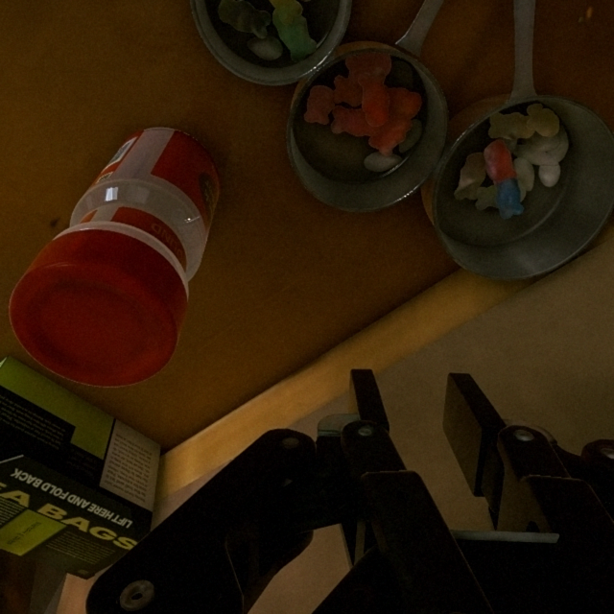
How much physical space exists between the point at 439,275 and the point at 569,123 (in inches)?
4.13

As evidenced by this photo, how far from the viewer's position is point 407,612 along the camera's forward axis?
0.072 m

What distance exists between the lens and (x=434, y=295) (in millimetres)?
299

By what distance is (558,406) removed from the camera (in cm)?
20.9

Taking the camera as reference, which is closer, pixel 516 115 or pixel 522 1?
pixel 522 1

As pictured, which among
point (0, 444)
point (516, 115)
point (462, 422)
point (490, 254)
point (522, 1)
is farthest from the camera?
point (0, 444)

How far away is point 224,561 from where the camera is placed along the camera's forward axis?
0.082 m

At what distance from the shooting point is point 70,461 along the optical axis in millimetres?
323

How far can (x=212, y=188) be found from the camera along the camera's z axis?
0.782 feet

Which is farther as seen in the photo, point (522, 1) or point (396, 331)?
point (396, 331)

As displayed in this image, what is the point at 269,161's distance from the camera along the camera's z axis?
260 mm

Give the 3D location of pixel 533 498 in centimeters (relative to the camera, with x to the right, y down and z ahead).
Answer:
(4.4, 3.7, 9.7)

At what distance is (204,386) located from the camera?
0.355 metres

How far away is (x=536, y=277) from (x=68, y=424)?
30.5cm

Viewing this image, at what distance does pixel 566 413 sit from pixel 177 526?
174mm

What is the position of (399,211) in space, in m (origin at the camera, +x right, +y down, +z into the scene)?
(0.052, -0.053, 0.279)

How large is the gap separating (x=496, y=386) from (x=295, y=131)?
157mm
